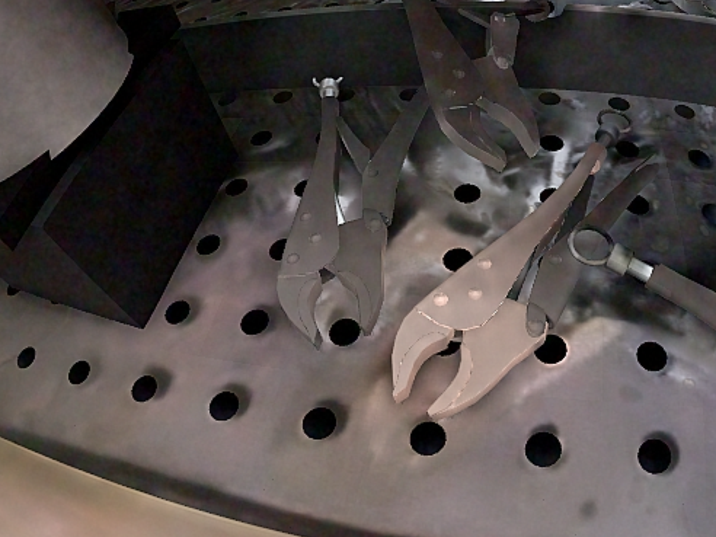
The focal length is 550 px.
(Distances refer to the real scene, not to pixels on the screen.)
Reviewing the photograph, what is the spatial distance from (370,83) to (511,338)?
245 mm

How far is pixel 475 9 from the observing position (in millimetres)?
328

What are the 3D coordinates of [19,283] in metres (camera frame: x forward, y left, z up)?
(0.328, 0.233, -0.011)

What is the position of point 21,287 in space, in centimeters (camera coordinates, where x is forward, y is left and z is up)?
(33.7, 23.9, -1.5)

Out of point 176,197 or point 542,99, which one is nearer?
point 176,197

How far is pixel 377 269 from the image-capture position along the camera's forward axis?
0.283 metres

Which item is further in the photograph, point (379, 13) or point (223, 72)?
point (223, 72)

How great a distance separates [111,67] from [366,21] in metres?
0.184

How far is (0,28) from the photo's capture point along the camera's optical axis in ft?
0.620

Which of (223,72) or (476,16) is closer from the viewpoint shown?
(476,16)

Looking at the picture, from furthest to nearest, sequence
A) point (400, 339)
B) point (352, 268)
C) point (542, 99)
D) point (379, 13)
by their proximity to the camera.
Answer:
point (542, 99) > point (379, 13) > point (352, 268) > point (400, 339)

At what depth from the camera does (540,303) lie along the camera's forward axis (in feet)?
0.817

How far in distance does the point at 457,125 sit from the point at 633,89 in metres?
0.167

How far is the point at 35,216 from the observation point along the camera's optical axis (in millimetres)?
228

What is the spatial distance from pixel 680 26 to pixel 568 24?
0.078m

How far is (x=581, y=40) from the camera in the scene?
1.070 ft

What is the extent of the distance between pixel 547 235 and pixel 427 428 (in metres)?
0.137

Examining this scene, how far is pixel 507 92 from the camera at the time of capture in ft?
0.985

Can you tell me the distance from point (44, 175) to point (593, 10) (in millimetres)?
335

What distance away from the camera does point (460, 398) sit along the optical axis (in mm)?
231

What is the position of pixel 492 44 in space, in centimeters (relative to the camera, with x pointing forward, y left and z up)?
(31.2, -8.3, 13.9)

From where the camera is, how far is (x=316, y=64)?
0.398m

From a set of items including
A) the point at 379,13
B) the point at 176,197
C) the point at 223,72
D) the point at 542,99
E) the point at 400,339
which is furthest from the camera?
the point at 223,72
